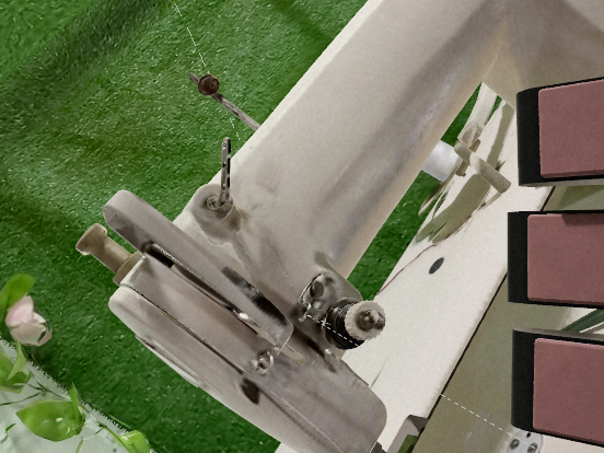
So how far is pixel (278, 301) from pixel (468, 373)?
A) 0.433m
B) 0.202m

B) 0.202m

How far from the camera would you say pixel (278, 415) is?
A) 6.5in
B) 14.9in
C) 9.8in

C) 9.8in

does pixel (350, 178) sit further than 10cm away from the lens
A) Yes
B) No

A) Yes

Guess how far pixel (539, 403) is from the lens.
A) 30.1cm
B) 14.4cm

B) 14.4cm

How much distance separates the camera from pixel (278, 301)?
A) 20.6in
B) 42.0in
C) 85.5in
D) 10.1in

D) 10.1in

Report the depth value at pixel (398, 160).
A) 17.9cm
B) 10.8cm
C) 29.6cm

C) 29.6cm

